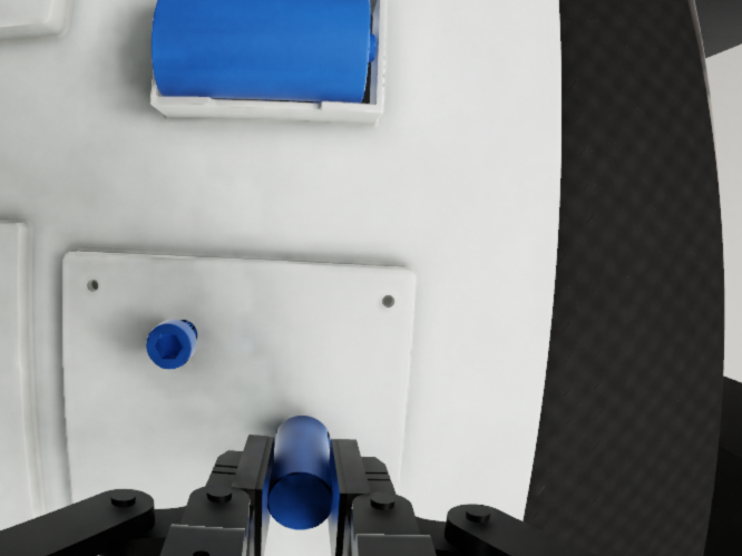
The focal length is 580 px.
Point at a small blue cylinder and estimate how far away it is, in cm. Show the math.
Location: (173, 337)
Endpoints: (146, 344), (195, 344)
Size in pixels = 195 - 146 = 49 px
Actual size ≈ 1.4 cm
Depth = focal length × actual size / size in pixels = 580 × 1.4 / 49 = 16.6 cm
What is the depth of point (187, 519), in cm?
9.8
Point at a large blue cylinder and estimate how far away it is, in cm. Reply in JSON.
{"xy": [330, 56], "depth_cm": 14.4}
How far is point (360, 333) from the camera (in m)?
0.173
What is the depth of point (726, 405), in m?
0.461
